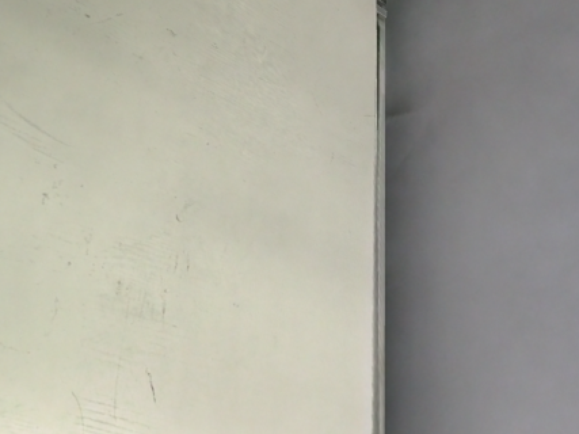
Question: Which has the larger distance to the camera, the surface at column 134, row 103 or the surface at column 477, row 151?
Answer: Between the surface at column 134, row 103 and the surface at column 477, row 151, the greater distance from the camera belongs to the surface at column 477, row 151.

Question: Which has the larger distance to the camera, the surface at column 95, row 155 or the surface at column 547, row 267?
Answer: Between the surface at column 95, row 155 and the surface at column 547, row 267, the greater distance from the camera belongs to the surface at column 547, row 267.

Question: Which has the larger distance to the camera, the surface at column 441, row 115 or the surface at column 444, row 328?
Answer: Between the surface at column 441, row 115 and the surface at column 444, row 328, the greater distance from the camera belongs to the surface at column 441, row 115.

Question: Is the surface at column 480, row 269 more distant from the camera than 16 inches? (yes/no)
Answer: yes

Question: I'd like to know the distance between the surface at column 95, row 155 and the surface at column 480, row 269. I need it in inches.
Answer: The actual distance between the surface at column 95, row 155 and the surface at column 480, row 269 is close to 13.0 inches.

